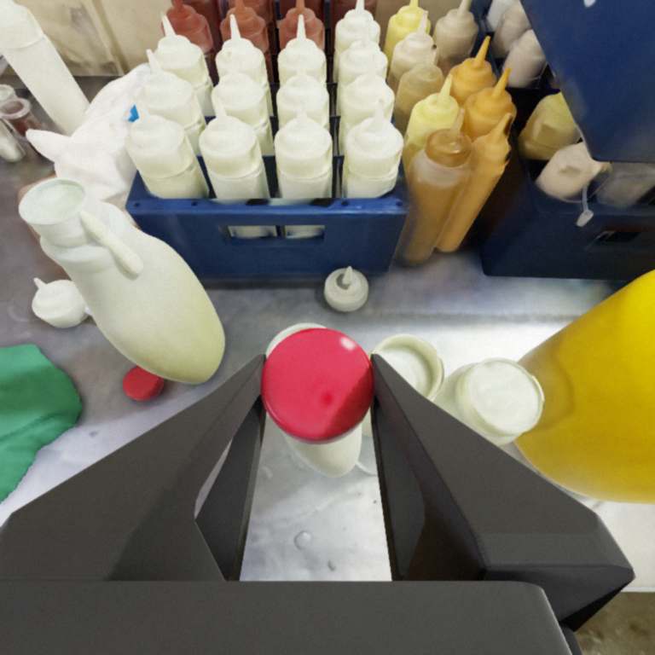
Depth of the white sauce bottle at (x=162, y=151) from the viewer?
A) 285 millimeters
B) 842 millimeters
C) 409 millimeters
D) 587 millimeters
A) 285 millimeters
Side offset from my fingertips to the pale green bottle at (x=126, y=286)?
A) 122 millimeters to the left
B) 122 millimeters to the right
A) 122 millimeters to the left
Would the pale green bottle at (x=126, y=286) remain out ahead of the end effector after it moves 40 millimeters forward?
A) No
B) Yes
B) Yes
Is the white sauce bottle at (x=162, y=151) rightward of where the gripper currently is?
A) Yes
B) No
B) No
